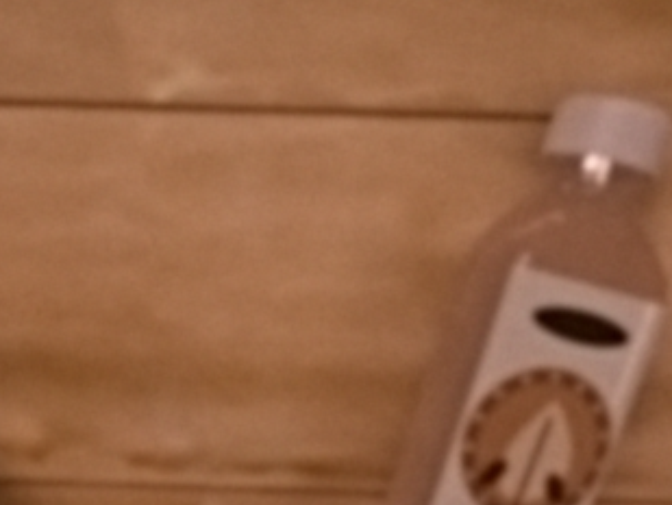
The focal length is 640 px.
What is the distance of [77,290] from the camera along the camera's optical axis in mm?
247

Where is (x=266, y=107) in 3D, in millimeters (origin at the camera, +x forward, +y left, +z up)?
(252, 27, 50)

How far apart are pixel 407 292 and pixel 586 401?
8.0 centimetres

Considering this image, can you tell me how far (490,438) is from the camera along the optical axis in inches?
7.91

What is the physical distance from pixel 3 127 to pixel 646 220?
0.248 m

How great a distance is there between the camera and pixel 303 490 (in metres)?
0.256

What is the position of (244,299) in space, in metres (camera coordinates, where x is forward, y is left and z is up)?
(0.252, 0.037, -0.021)

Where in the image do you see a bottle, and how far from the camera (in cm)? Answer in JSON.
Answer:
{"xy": [577, 290], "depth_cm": 20.2}

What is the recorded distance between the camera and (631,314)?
0.203 meters

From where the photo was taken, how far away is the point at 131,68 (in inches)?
9.78

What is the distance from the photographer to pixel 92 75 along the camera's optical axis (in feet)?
0.812

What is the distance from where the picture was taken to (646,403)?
0.862 ft

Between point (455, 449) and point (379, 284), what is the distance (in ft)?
0.251

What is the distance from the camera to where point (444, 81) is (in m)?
0.256

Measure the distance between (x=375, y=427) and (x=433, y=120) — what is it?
121 millimetres
